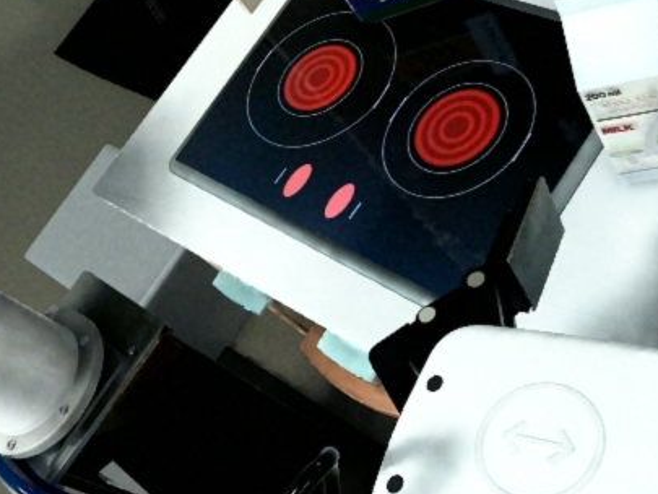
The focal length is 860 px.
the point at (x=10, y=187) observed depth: 167.4 cm
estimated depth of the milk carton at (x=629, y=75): 33.9 cm
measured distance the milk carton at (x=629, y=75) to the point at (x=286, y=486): 74.4 cm
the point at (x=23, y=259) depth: 153.4 cm
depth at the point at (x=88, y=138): 161.7 cm
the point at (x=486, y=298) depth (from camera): 29.2 cm
